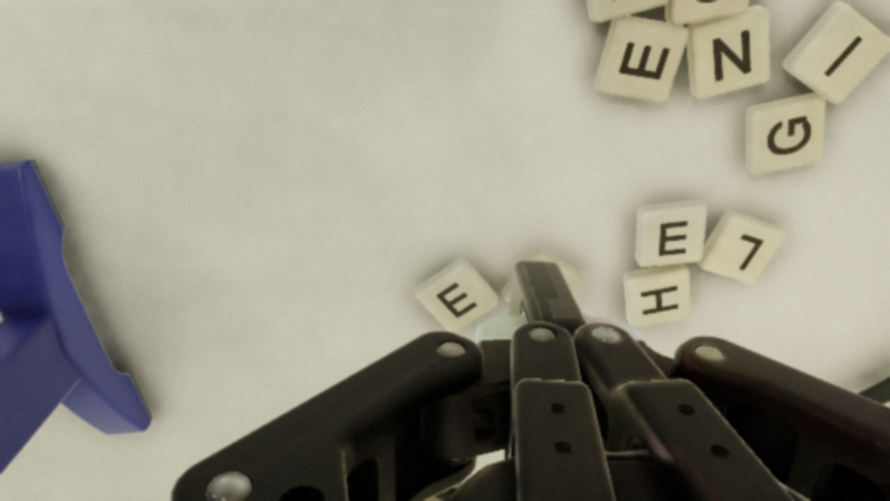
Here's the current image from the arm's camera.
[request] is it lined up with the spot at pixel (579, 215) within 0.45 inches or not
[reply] no
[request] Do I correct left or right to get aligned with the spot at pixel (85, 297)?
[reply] To bring the tool in line with the spot at pixel (85, 297), nudge it left.
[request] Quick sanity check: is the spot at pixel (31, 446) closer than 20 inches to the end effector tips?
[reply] yes
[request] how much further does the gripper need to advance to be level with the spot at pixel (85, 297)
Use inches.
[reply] Along where the gripper points, the separation between its tips and the spot at pixel (85, 297) is 1.4 inches.
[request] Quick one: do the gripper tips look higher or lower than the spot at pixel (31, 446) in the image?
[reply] The gripper tips are higher in the image.
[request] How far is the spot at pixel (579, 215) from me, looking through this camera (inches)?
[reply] The spot at pixel (579, 215) appears at a camera distance of 7.6 inches.
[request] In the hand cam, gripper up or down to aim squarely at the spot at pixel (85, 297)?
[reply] In this camera frame, the fingers aim at the spot at pixel (85, 297) once they move down.
